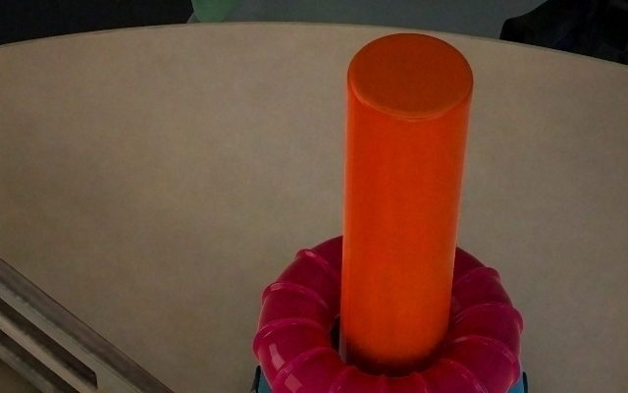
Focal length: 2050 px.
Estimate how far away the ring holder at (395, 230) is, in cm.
65.4
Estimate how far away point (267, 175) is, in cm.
87.3
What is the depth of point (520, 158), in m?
0.883
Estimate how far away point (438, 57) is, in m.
0.638
